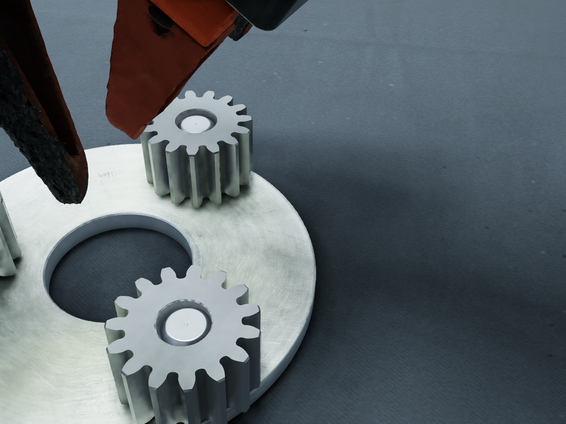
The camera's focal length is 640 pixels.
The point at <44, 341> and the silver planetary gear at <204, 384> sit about 6 cm from each other.
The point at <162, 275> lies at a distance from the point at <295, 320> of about 5 cm.
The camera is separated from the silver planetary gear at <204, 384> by 17 cm.
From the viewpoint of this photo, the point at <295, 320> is 21 cm away.
